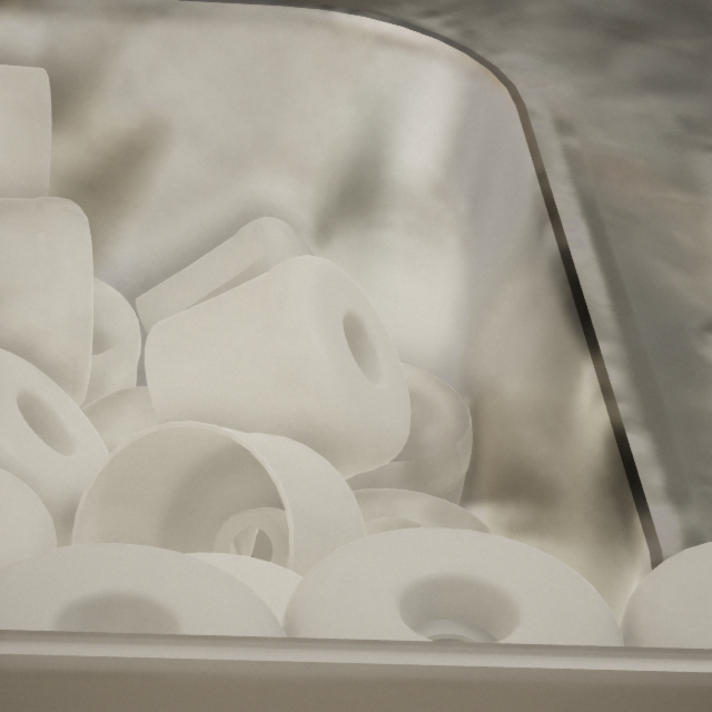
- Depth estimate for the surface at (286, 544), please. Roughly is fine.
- 26 inches
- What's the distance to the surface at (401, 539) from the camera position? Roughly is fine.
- 18 inches
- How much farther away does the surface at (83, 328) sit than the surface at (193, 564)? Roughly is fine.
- 9 inches
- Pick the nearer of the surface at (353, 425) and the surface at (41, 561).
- The surface at (41, 561)
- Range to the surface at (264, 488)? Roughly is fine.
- 26 inches
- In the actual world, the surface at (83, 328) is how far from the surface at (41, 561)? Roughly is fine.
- 10 inches
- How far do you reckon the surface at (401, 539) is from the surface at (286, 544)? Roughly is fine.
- 8 inches
